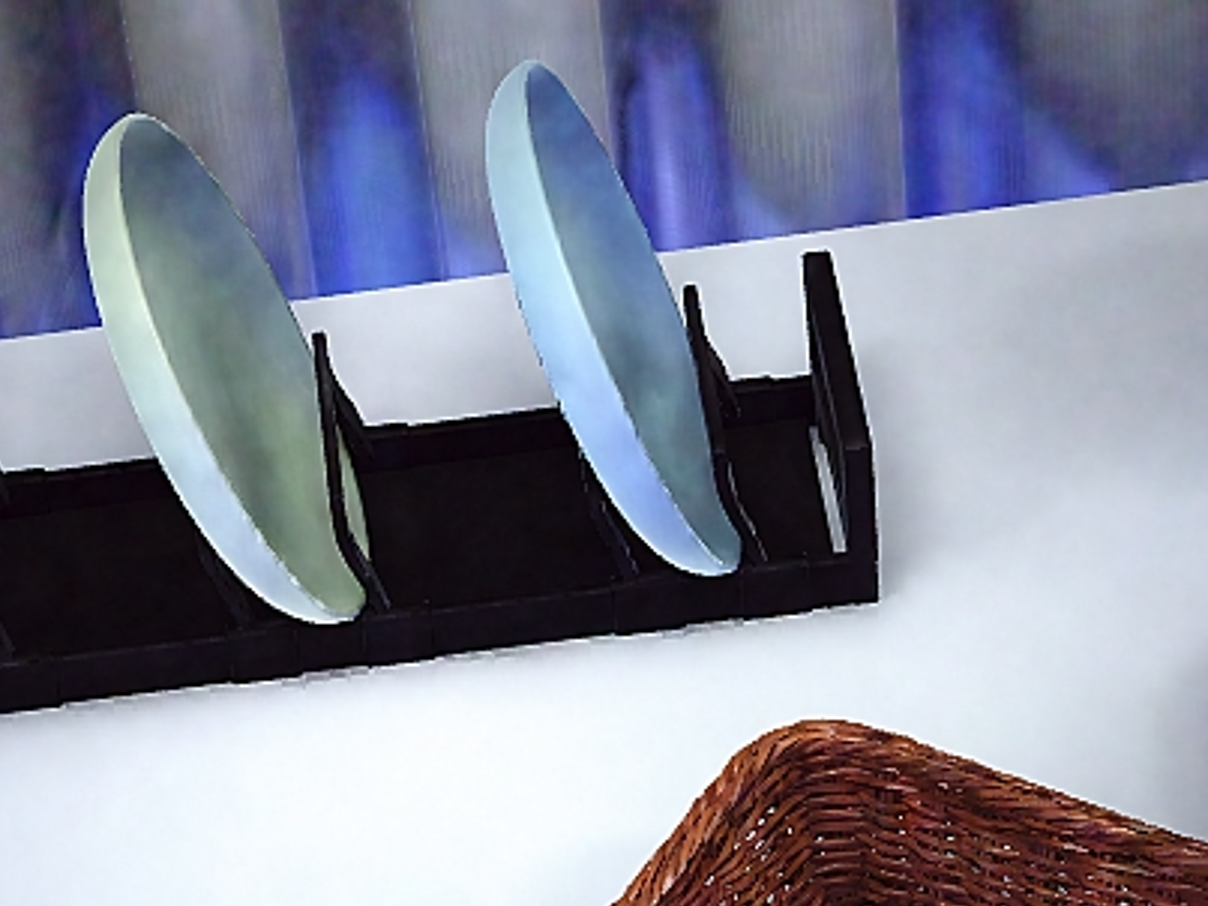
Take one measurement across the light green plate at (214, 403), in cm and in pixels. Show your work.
Physical size ~ 18.8 cm
Edges: (107, 132), (335, 622)
Size in the image = sqrt((335 - 107)**2 + (622 - 132)**2) = 540 px
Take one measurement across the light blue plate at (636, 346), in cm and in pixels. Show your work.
Physical size ~ 18.6 cm
Edges: (506, 78), (705, 575)
Size in the image = sqrt((705 - 506)**2 + (575 - 78)**2) = 535 px
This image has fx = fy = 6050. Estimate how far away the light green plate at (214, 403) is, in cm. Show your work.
Distance = focal length * physical size / size in the image = 6050 * 18.8 / 540 = 210.6 cm
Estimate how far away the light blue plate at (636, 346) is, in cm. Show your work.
Distance = focal length * physical size / size in the image = 6050 * 18.6 / 535 = 210.3 cm
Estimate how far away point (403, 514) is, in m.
2.22
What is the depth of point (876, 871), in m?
2.02
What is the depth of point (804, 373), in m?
2.27
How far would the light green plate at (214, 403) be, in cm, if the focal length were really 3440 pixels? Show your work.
Distance = focal length * physical size / size in the image = 3440 * 18.8 / 540 = 119.8 cm
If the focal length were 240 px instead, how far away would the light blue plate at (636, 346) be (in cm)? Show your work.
Distance = focal length * physical size / size in the image = 240 * 18.6 / 535 = 8.3 cm
